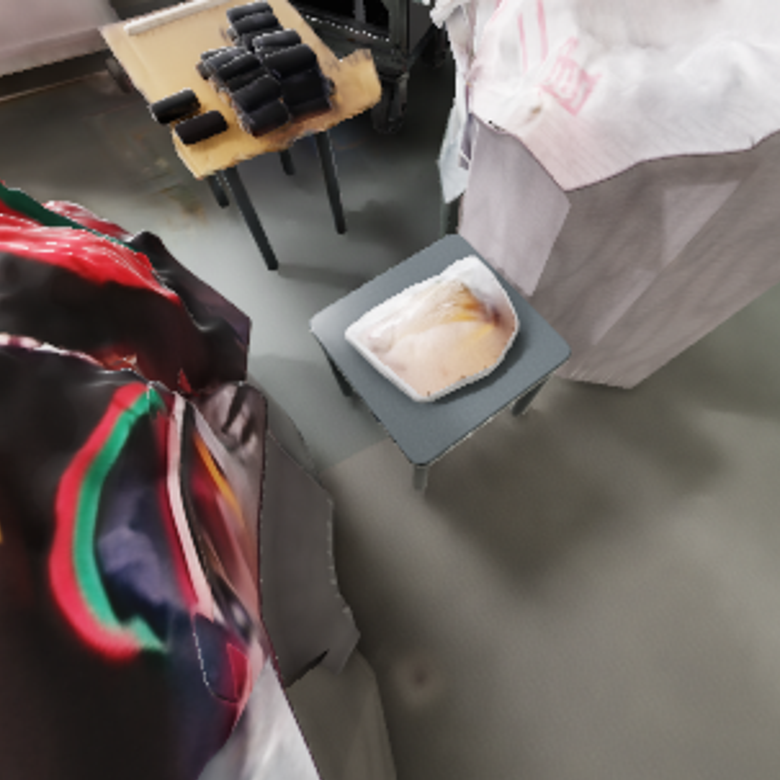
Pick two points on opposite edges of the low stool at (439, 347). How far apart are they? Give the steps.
Physical size ≈ 29.5 cm
Opposite edges: (365, 405), (514, 291)
Size in the image = √((514 − 365)² + (405 − 291)²) = 188 px
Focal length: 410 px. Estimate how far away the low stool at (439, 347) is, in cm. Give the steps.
Distance from the camera = focal length × physical size ÷ size in the image = 410 × 29.5 ÷ 188 = 64.3 cm
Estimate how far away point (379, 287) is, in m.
0.636
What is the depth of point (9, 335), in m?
0.266
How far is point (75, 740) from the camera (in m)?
0.207
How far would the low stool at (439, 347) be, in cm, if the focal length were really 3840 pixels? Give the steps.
Distance from the camera = focal length × physical size ÷ size in the image = 3840 × 29.5 ÷ 188 = 602.6 cm
